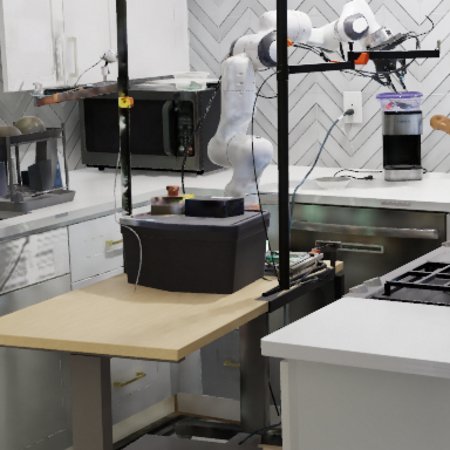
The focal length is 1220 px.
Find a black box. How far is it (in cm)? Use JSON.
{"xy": [204, 203], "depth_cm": 361.4}
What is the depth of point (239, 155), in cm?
382.9
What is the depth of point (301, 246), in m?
4.259
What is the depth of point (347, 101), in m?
4.763
